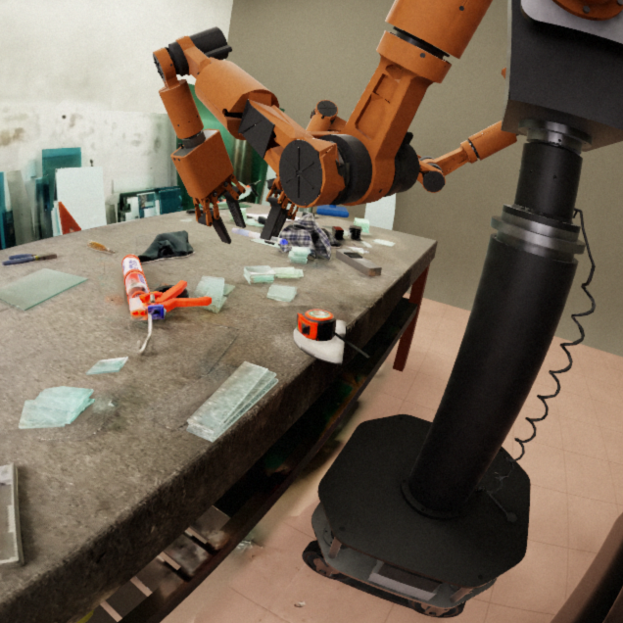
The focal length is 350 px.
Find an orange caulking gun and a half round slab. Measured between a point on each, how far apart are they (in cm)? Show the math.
Orange caulking gun: at (138, 300), depth ≈ 62.2 cm
Half round slab: at (320, 348), depth ≈ 59.4 cm
Difference in the image plane ≈ 36.0 cm
Depth difference = 62.2 - 59.4 = 2.8 cm
Total distance = √(difference in the image plane² + depth difference²) = √(36.0² + 2.8²) = 36.1 cm
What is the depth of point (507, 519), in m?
0.576
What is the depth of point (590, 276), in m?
0.411
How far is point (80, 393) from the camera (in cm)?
39.8
